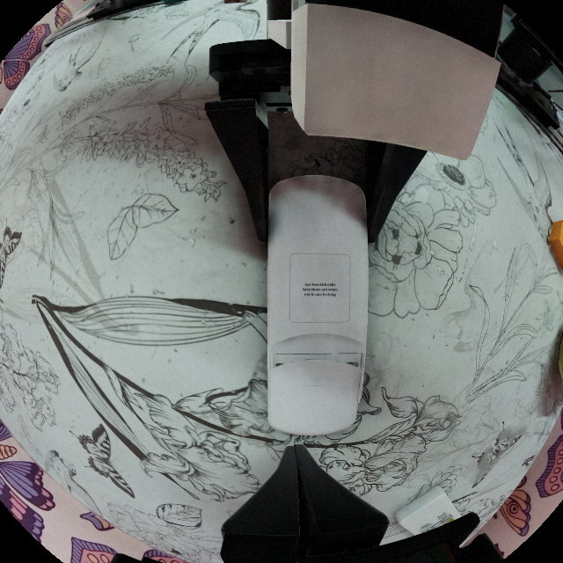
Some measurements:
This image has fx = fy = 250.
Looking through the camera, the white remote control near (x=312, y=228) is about 0.130 meters away.
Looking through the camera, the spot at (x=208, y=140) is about 0.152 meters away.
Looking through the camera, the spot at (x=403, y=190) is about 0.148 meters away.
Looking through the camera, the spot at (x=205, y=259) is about 0.151 meters away.
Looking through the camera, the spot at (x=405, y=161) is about 0.093 meters away.
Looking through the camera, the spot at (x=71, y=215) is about 0.155 meters away.
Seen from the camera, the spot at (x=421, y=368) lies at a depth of 0.146 meters.
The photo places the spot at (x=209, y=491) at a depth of 0.148 meters.
